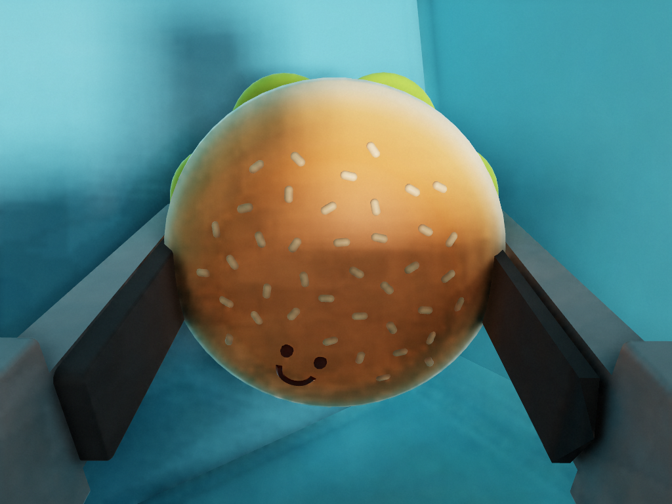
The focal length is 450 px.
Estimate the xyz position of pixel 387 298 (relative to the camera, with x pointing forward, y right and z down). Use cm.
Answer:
(6.2, 0.7, 0.6)

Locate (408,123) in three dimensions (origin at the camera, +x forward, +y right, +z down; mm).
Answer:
(61, 10, -17)

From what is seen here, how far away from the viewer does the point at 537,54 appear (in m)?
0.10

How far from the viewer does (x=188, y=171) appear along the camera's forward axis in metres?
0.07

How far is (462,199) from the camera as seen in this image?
2.46 inches

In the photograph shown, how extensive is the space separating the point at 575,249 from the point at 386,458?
70mm

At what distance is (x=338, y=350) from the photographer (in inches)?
2.56

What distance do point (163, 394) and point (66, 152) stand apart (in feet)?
0.19

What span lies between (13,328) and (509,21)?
13.1cm

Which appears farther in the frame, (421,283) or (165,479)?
(165,479)

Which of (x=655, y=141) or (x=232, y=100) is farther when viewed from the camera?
(x=232, y=100)

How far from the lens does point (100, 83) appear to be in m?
0.10

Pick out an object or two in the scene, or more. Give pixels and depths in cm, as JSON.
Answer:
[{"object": "orange toy hamburger", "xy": [315, 184], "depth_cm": 5.9}]

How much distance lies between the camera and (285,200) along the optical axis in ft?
0.19

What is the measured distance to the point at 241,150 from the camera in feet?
0.20

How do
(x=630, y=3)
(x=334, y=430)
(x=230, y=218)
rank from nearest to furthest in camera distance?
1. (x=230, y=218)
2. (x=630, y=3)
3. (x=334, y=430)

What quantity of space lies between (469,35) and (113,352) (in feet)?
0.38

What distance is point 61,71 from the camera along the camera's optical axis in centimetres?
9.1
